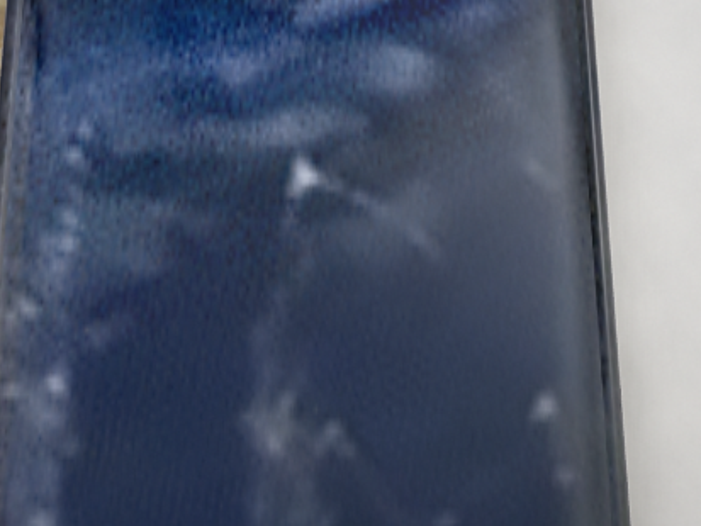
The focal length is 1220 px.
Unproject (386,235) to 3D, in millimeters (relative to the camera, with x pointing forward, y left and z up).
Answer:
(169, -5, 4)

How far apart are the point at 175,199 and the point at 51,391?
0.032m

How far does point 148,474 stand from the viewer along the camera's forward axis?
0.157 m

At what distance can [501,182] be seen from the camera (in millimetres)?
172

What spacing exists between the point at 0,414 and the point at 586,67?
0.313 ft

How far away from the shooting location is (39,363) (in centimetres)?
16.2

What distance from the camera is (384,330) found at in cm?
16.5

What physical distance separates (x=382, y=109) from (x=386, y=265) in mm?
24

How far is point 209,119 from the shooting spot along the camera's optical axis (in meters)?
0.174

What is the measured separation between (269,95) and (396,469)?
57 millimetres

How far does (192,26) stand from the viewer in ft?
0.587

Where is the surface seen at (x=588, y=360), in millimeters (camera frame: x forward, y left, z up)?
(164, -32, -13)

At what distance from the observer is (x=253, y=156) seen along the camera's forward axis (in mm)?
173

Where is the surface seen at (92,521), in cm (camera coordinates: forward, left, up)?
(15.5, 3.3, -3.3)

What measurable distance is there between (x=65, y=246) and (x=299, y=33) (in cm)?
4.6

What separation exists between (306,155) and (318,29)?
2.0 centimetres

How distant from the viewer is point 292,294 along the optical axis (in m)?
0.166

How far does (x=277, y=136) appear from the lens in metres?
0.174
